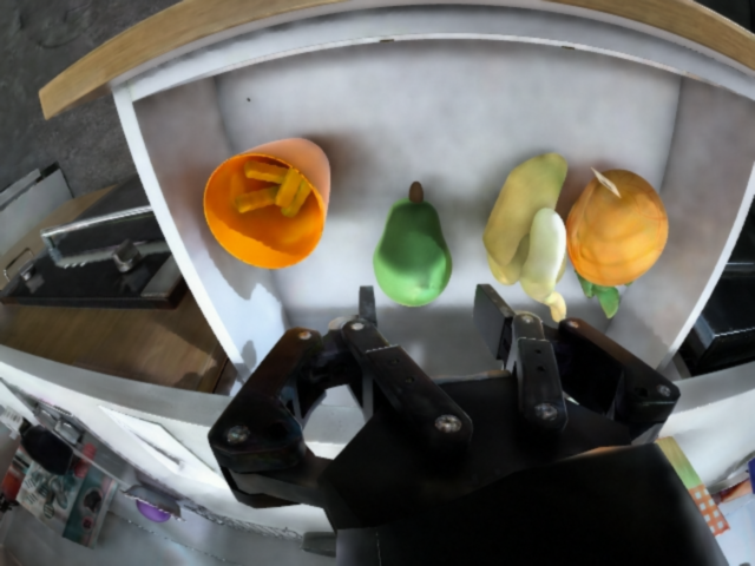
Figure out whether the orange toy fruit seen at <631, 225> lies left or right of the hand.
I'm going with right.

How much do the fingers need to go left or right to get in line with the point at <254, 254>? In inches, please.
4.1 inches to the left to line up with the point at <254, 254>.

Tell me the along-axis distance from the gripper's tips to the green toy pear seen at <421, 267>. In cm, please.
That'd be 5.1 centimeters.

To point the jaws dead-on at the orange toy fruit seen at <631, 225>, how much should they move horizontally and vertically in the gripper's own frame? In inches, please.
The alignment correction needed for the orange toy fruit seen at <631, 225> in the gripper frame is 5.5 inches to the right and 1.6 inches up.

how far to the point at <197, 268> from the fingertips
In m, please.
Close to 0.147 meters.

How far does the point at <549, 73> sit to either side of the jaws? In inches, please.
My estimate is 3.9 inches to the right.

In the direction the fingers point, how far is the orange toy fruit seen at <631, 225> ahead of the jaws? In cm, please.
The orange toy fruit seen at <631, 225> is 1.2 centimeters ahead.

